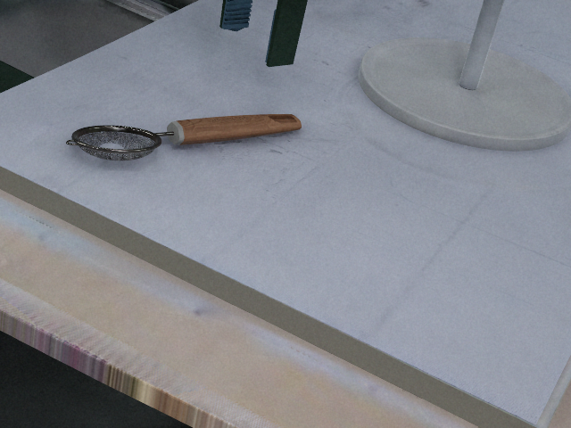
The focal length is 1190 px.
distance from camera to point 264,28 (centimetres)? Tell me briefly. Roughly 118.6 cm.
distance from camera to the white stand near 490,80 (centimetres)? Tell me briefly. Roughly 114.7 cm.
distance from camera to the wooden handled mesh strainer near 184,130 (centimetres)? Tell me briefly. Roughly 93.5 cm.
distance from camera to point 398,31 (centimetres)? Tell me briefly. Roughly 124.3 cm.
